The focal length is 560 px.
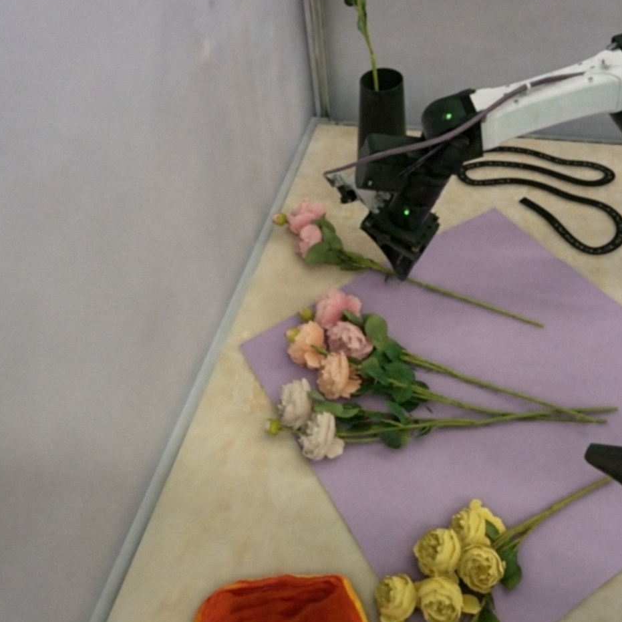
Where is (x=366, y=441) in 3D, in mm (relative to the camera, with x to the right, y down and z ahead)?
(76, 179, 763)

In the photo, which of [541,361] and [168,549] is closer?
[168,549]

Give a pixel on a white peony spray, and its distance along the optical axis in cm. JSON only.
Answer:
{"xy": [314, 423], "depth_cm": 74.6}

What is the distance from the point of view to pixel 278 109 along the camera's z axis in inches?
41.87

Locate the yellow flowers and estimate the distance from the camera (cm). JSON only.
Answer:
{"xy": [487, 538], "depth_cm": 64.8}

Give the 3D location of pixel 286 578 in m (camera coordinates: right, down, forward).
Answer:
(-0.029, 0.314, 0.654)

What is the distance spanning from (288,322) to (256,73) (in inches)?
16.46

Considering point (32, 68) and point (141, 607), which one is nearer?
point (32, 68)

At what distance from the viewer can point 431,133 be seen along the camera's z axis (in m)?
0.704

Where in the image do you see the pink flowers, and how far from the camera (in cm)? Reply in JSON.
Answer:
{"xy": [372, 338], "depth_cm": 83.3}

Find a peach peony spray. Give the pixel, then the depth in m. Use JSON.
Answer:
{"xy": [330, 377], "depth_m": 0.788}

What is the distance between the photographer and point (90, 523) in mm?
656

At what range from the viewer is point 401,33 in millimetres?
1118

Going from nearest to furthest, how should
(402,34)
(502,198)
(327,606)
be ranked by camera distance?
(327,606) → (502,198) → (402,34)

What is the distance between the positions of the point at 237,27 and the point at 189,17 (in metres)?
0.153

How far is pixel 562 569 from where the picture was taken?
25.60 inches

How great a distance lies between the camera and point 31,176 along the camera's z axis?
494 millimetres

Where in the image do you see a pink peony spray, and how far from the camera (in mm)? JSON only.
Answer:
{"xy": [311, 250], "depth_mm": 963}

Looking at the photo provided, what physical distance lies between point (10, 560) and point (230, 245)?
1.810ft

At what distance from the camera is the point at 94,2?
54.2 cm

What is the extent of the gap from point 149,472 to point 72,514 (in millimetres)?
164

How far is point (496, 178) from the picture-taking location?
42.17 inches
